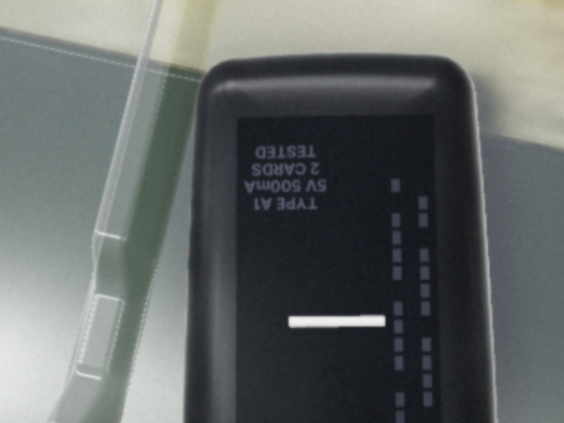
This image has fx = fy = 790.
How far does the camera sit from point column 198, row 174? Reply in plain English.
From the viewpoint of this photo, point column 198, row 174 is 123 mm away.
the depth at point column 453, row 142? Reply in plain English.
From the lens, point column 453, row 142 is about 119 mm away.
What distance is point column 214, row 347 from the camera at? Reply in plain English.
The depth of point column 214, row 347 is 118 mm.
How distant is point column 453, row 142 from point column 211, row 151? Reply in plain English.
Between point column 211, row 151 and point column 453, row 142, the distance is 37 mm.
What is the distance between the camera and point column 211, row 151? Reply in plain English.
Seen from the camera, point column 211, row 151 lies at a depth of 122 mm.
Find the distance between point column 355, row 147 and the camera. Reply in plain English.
The z-distance from the camera to point column 355, row 147 is 118 mm.
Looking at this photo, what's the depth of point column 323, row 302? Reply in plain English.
The camera sees point column 323, row 302 at a depth of 116 mm.
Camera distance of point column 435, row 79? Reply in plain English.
The camera's distance to point column 435, row 79 comes out to 120 mm.
